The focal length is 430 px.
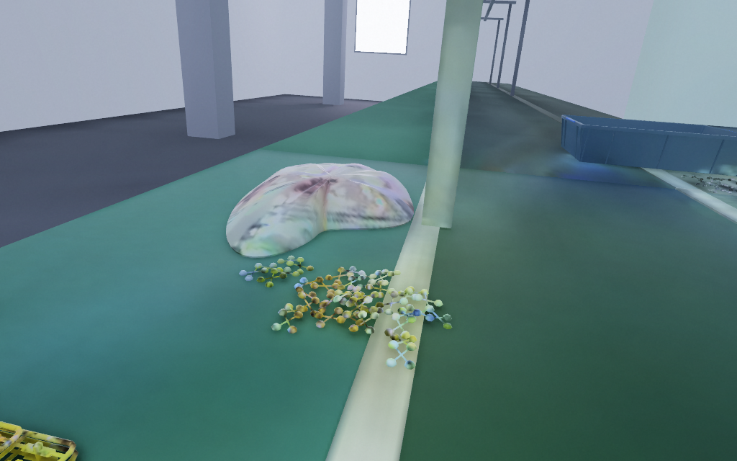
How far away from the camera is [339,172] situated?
80.3 cm

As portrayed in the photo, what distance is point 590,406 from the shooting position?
0.34 metres

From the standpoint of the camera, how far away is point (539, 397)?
349mm

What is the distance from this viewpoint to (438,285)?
51.8cm

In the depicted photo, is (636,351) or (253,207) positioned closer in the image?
(636,351)

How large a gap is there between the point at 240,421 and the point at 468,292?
0.957ft

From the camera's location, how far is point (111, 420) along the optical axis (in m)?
0.31

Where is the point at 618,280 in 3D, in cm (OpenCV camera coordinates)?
(32.2, 6.4, 55.9)

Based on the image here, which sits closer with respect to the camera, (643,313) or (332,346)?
(332,346)

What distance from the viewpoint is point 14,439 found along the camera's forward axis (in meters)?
0.27

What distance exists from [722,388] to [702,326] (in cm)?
11.3

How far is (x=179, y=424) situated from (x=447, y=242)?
44.2cm

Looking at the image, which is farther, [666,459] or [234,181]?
[234,181]

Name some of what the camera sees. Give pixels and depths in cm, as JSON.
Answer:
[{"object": "plastic runner", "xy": [29, 447], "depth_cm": 26.6}]

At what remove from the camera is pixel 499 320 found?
45.4cm

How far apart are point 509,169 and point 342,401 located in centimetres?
96.5

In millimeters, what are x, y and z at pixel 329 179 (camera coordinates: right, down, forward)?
(-68, -89, 759)

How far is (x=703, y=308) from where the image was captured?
1.645 ft
